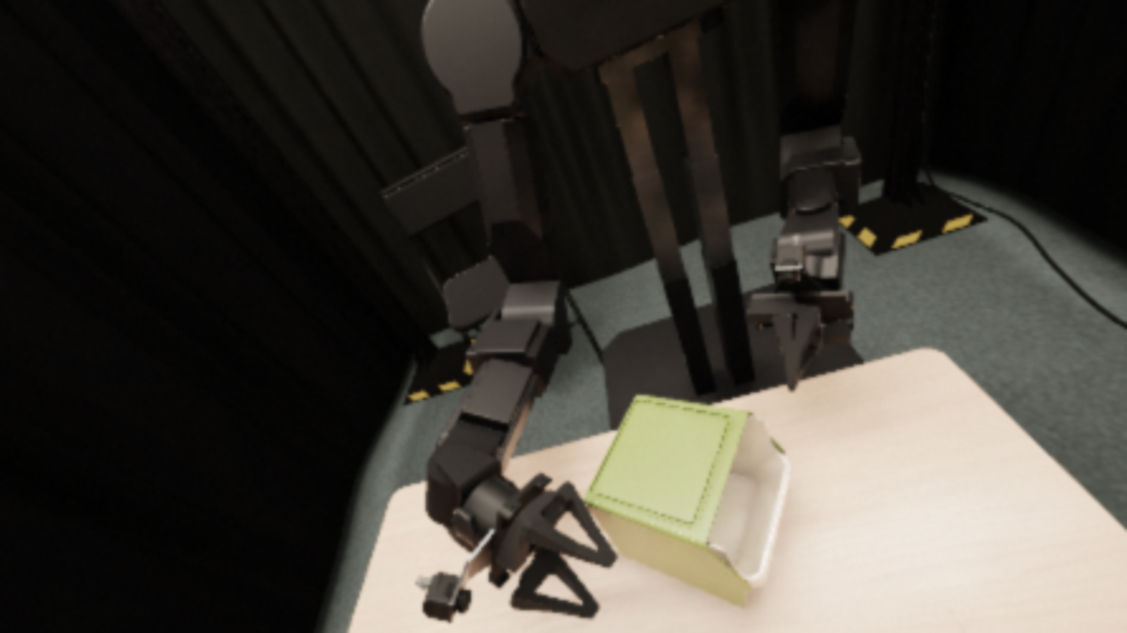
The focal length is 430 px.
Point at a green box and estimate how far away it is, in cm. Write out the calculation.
Position in the image: (720, 477)
Endpoints: (608, 449), (779, 524)
Apparent size = sqrt((779 - 608)^2 + (524 - 449)^2) = 187 px
Physical size ≈ 17.2 cm
Depth = focal length * physical size / apparent size = 430 * 17.2 / 187 = 39.6 cm
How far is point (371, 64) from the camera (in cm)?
154.7
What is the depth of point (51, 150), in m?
1.159
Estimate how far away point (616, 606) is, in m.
0.459
